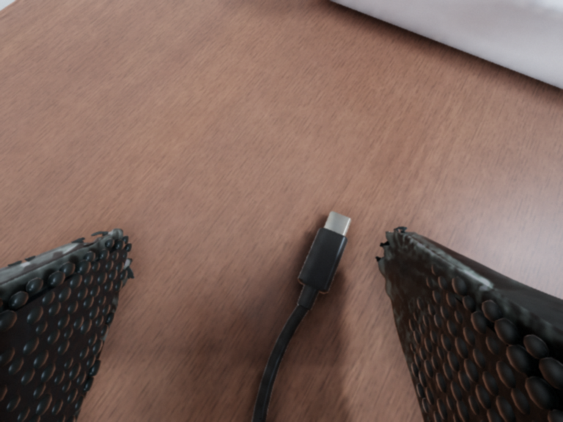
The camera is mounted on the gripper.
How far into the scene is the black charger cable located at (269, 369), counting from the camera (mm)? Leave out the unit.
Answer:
88
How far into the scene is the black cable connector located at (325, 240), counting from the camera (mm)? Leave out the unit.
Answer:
100
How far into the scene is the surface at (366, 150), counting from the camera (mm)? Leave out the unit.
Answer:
121
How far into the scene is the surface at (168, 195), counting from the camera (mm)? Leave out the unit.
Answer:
114
